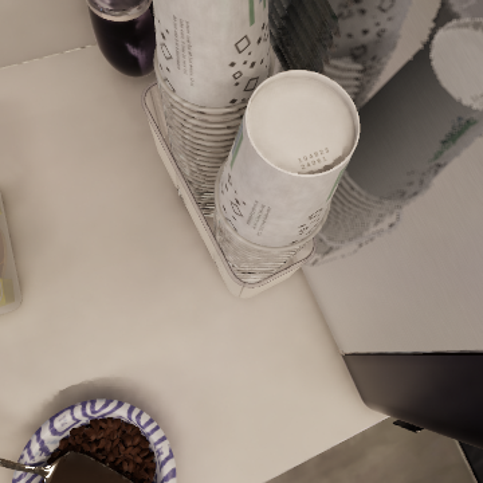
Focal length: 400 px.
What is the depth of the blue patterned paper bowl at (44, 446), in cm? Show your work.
True size ≈ 12.8 cm
Edge pixels: (40, 427), (171, 448)
Size in pixels = √((171 - 40)² + (448 - 427)²) = 133 px
Distance = focal length · true size / size in pixels = 400 · 12.8 / 133 = 38.5 cm
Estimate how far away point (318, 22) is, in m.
0.26
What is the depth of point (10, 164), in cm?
49.9
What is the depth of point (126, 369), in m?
0.45
